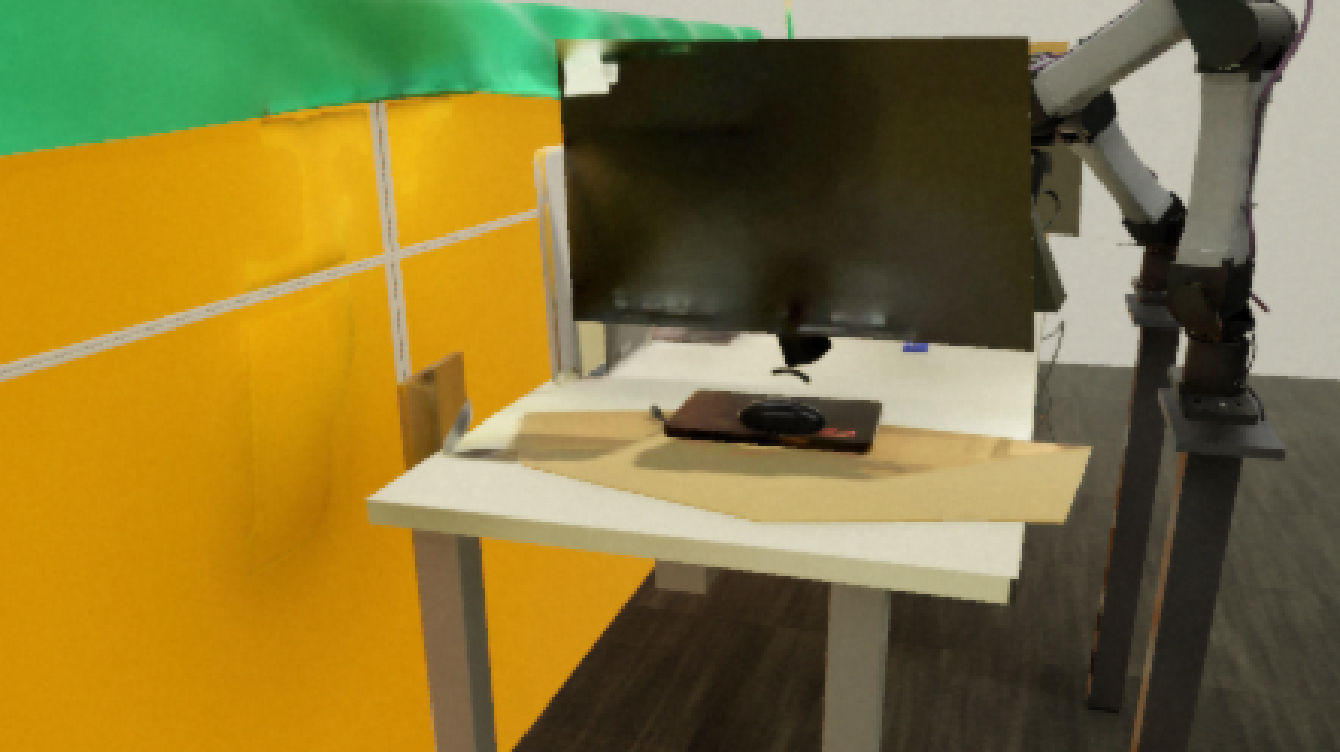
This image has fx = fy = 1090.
The camera sees the black monitor at (817, 177) at a depth of 112.9 cm.
The real width of the black monitor at (817, 177) is roughly 49.6 cm.
From where the picture was taken, the brown cardboard sheet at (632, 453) is about 117.0 cm away.
